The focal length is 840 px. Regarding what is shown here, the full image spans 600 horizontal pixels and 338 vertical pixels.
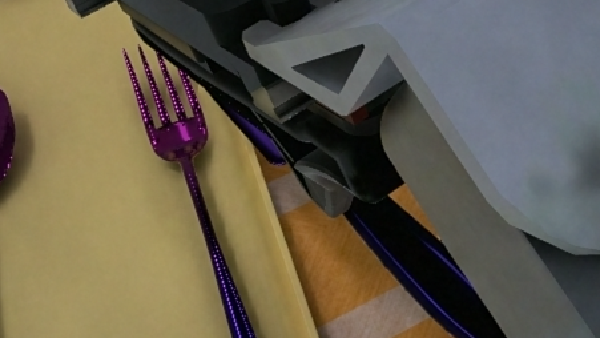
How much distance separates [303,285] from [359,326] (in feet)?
0.090

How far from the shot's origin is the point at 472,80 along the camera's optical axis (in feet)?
0.262

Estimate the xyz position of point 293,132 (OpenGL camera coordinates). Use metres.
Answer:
(-0.001, 0.006, -0.146)

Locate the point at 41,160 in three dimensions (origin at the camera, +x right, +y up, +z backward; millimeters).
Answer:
(-102, 3, -364)

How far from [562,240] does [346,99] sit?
0.111 ft

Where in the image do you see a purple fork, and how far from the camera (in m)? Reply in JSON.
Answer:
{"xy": [174, 137], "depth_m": 0.356}

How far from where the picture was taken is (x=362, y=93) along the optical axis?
0.315 ft

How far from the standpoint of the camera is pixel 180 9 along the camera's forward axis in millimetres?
140

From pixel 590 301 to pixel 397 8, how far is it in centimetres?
3.5

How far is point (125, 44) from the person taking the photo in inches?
15.68

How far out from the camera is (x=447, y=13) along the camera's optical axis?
0.265ft

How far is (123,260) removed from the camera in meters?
0.326

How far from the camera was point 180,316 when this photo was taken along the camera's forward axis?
12.09 inches

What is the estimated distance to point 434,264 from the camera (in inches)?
9.06
